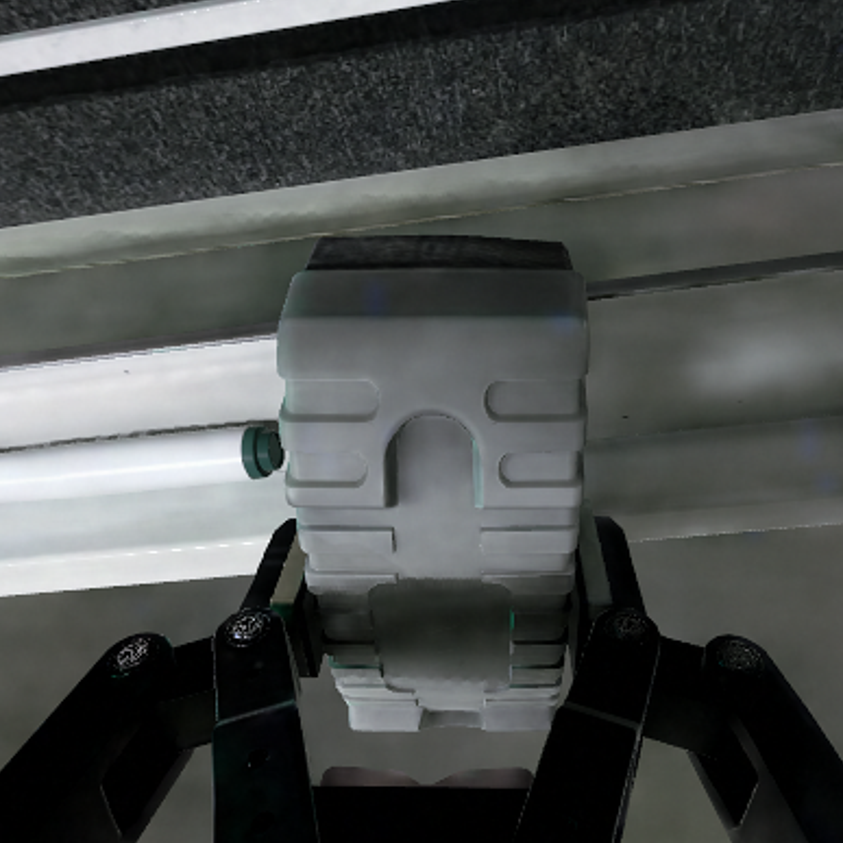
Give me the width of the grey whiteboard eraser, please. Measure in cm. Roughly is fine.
about 5 cm
